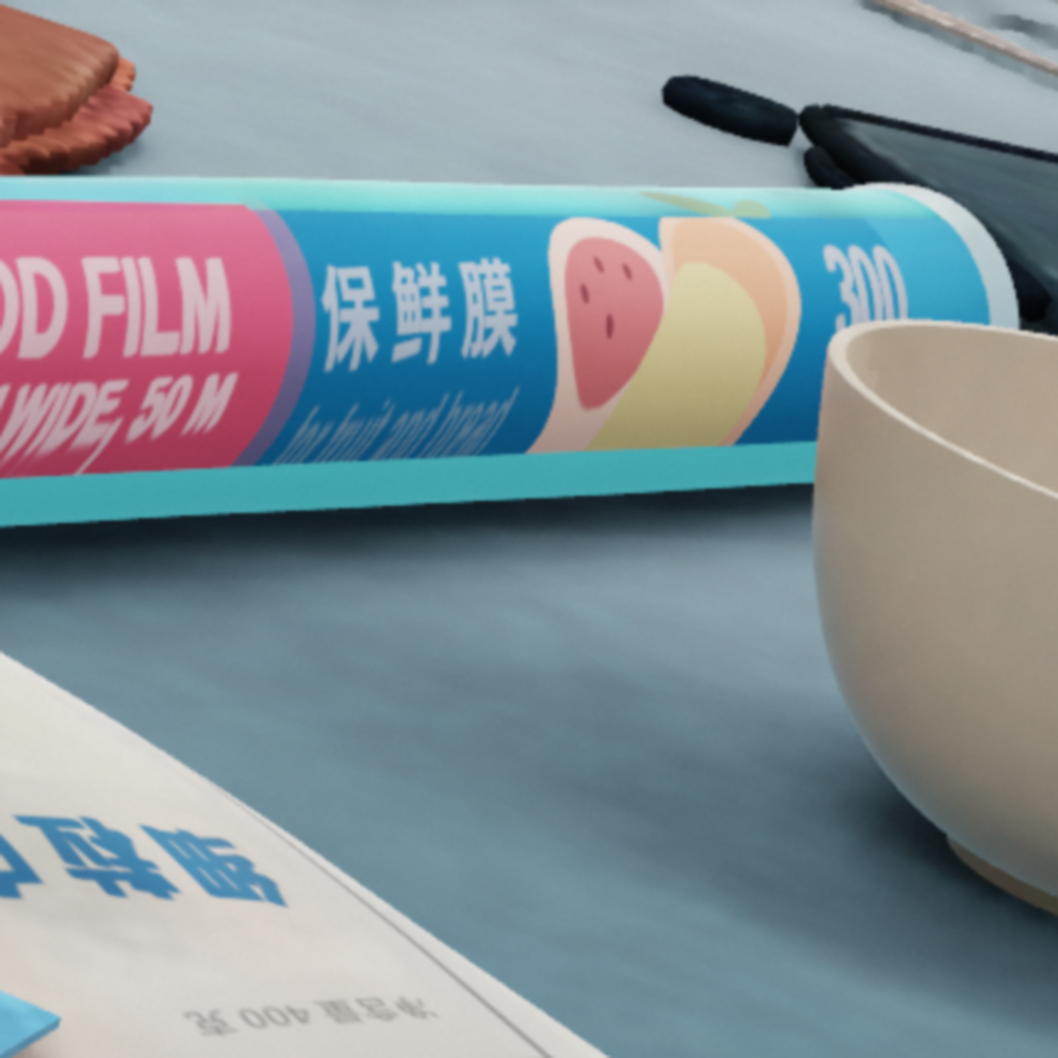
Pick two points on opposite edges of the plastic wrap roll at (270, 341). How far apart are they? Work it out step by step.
Physical size ≈ 4.8 cm
Opposite edges: (270, 177), (270, 510)
Size in pixels = 510 - 177 = 333 px
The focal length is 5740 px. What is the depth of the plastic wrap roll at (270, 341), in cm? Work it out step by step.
Depth = focal length × physical size / size in pixels = 5740 × 4.8 / 333 = 82.7 cm
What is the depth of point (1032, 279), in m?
1.14
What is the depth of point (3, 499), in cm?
77.4
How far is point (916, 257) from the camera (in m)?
0.94
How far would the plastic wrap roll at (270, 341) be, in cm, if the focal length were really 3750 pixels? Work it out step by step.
Depth = focal length × physical size / size in pixels = 3750 × 4.8 / 333 = 54.1 cm
